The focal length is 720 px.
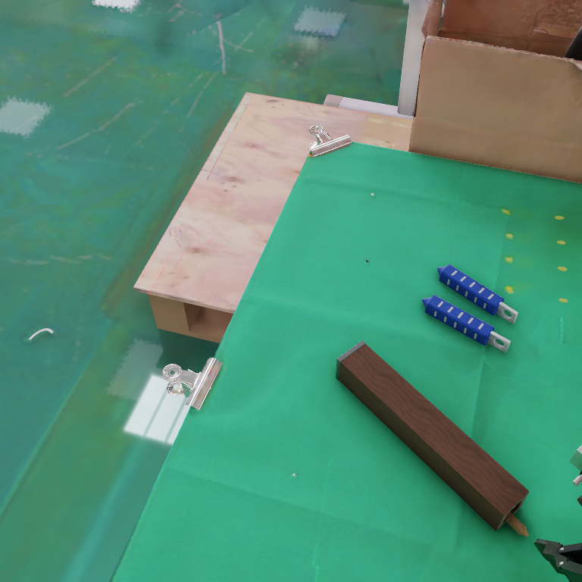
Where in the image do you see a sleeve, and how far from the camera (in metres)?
(413,426), 0.816 metres

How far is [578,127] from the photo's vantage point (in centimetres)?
106.9

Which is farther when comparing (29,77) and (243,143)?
(29,77)

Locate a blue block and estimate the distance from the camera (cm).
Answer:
(449, 274), 98.8 cm

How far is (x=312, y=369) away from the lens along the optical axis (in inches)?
36.17

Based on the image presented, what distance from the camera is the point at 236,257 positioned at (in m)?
1.736

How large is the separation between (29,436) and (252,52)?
1.607 meters

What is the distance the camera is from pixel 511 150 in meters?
1.137

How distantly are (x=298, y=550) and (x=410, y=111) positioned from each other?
1766mm

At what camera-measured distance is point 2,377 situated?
1729mm

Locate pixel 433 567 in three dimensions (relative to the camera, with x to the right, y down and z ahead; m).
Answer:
(0.150, 0.291, 0.757)

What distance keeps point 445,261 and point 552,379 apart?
228mm

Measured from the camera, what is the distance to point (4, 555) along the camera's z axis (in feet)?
4.767

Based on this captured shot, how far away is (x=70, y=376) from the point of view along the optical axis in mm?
1727

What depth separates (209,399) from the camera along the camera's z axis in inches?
35.16

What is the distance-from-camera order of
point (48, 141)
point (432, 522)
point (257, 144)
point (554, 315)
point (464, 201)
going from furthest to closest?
point (48, 141) → point (257, 144) → point (464, 201) → point (554, 315) → point (432, 522)

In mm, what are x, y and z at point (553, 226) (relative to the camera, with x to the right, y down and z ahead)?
(391, -95, 1073)

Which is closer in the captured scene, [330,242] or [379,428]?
[379,428]

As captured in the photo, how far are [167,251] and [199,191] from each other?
224 millimetres

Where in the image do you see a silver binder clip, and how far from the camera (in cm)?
[198, 383], 90.1 cm
